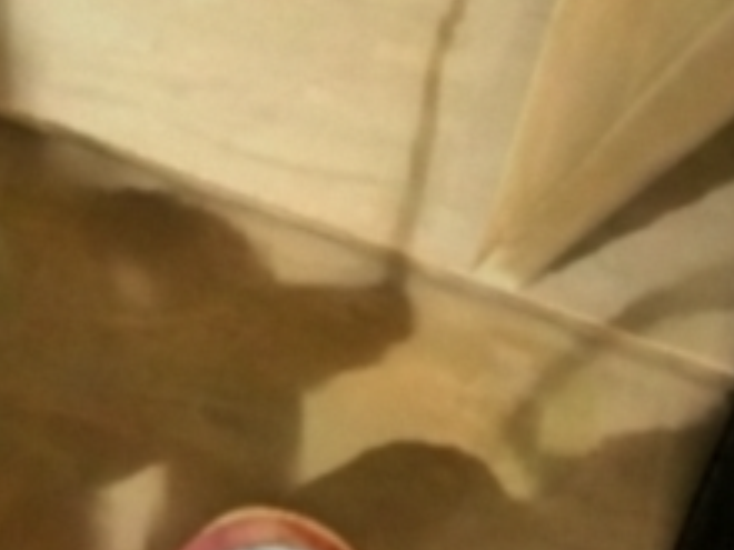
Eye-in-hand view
Is distance camera to the surface at 205,205 smaller than 0.5m? True or false? True.
Report the depth value at the surface at 208,15. Answer in a sentence. The distance between the lens and the surface at 208,15 is 0.305m.
Estimate the distance from the camera to the surface at 321,485. Answer in a sentence. As far as I can tell, the surface at 321,485 is 0.250m from the camera.
Determine the additional camera distance of the surface at 725,338 over the surface at 395,545. Answer in a sentence. Along the optical axis, the surface at 725,338 lies beyond the surface at 395,545 by 0.045m.
Is the surface at 462,501 more distant from the camera than 0.2m? True or false? True.
